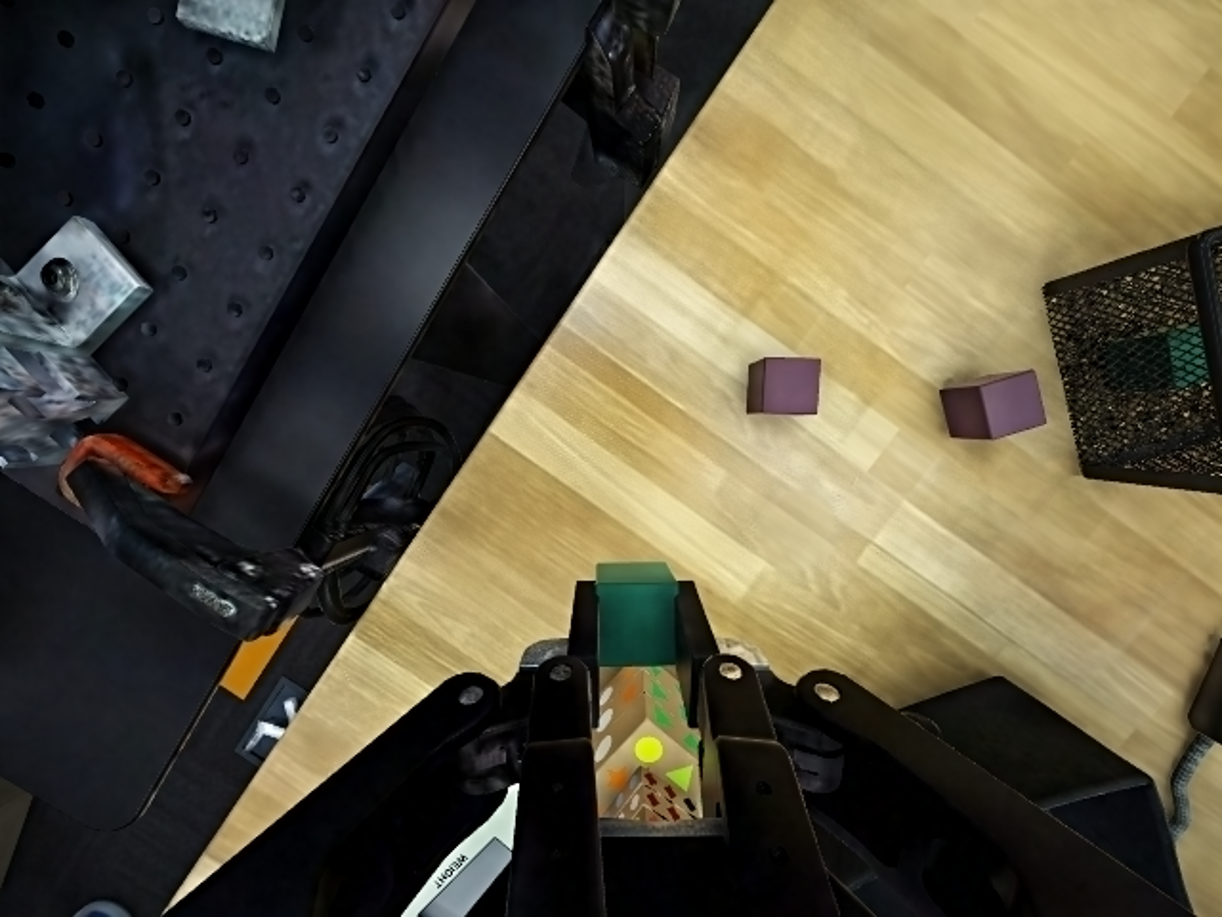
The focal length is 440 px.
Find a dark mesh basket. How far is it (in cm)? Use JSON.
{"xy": [1201, 287], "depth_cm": 15.8}
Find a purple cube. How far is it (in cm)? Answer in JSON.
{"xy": [1020, 396], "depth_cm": 19.5}
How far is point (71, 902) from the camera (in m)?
1.070
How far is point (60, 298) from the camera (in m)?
0.162
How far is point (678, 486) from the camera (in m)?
0.228
